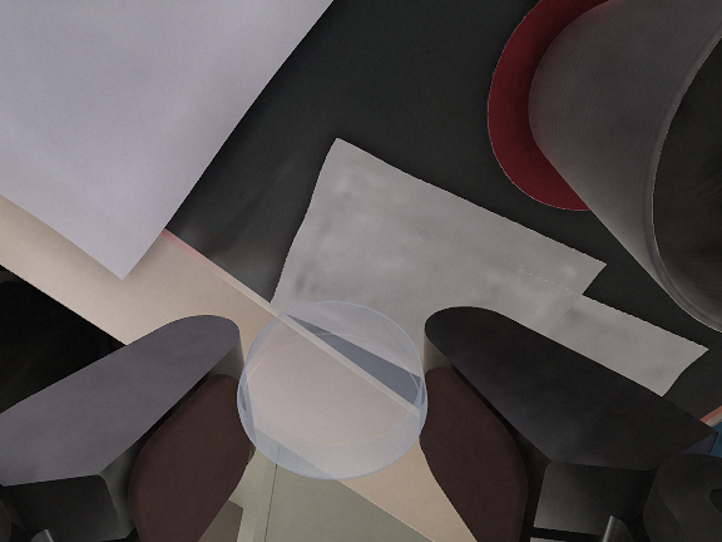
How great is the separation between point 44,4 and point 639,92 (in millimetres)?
187

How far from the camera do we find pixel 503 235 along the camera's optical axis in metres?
0.207

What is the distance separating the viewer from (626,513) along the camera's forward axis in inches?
3.03

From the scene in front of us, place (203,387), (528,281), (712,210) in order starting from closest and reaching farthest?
(203,387)
(712,210)
(528,281)

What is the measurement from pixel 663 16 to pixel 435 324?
0.257 feet

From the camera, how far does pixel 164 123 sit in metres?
0.180

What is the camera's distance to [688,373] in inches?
9.67

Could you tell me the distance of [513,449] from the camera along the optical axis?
80mm

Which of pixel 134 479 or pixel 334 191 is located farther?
pixel 334 191

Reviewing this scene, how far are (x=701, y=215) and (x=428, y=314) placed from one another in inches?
4.25

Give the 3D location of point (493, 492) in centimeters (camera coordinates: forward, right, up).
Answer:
(8.6, 2.3, -3.9)

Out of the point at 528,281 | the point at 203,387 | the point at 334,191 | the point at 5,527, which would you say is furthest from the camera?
the point at 528,281

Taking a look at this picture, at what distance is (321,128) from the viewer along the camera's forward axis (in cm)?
18.7

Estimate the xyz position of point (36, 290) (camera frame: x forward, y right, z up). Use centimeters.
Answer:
(71.8, -49.6, -3.0)

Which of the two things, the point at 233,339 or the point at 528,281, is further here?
the point at 528,281

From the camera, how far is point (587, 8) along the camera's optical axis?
6.69 inches

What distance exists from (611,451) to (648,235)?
4.4 cm

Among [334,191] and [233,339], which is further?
[334,191]

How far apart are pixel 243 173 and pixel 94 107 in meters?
0.060

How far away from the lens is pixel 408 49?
17.6 cm

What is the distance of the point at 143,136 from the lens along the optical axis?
0.182 metres

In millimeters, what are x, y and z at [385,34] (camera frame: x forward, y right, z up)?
(173, 9, 85)

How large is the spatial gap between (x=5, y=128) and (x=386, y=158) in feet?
0.487
